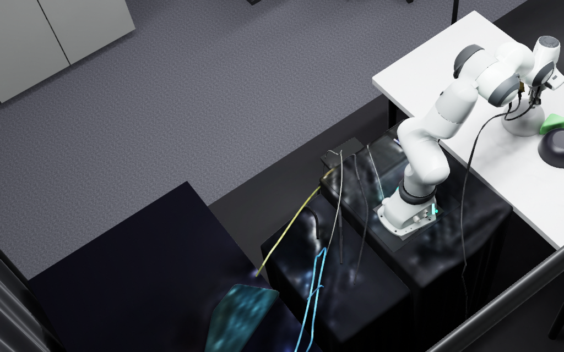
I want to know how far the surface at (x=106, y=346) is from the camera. Depth: 2.62 metres.
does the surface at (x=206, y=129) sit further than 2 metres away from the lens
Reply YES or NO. YES.
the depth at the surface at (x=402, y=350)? It's about 2.99 metres away.
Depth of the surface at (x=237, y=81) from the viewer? 4.21 metres.
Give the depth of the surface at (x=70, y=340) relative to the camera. Depth: 2.65 metres.
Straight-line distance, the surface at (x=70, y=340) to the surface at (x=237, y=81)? Around 1.99 metres, point to point.
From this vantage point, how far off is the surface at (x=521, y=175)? The camera is 2.79 metres from the surface at (x=521, y=175).
